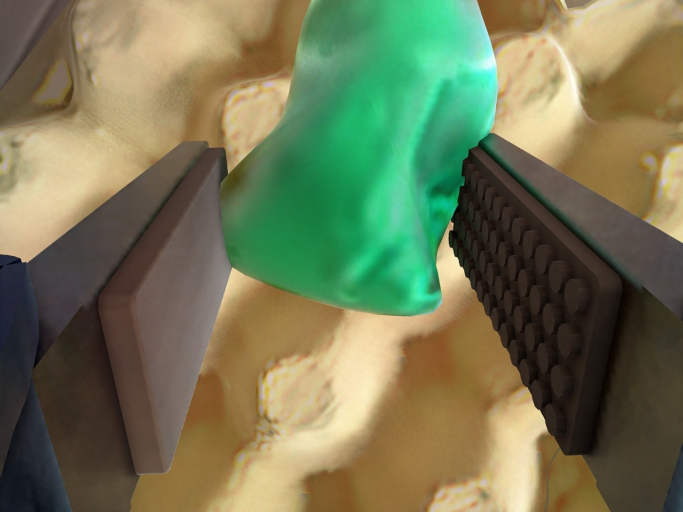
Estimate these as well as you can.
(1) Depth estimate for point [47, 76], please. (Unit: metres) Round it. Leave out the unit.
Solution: 0.18
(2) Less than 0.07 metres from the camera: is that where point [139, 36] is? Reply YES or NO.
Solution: NO
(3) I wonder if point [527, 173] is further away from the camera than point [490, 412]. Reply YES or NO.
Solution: NO
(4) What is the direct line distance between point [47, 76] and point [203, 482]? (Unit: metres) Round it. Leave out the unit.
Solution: 0.14
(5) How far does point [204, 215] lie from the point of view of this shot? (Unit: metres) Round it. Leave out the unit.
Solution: 0.08
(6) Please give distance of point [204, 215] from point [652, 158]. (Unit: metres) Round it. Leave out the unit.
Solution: 0.12
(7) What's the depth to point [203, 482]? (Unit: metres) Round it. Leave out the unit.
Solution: 0.15
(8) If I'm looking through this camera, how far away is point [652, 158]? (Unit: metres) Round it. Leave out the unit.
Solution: 0.14
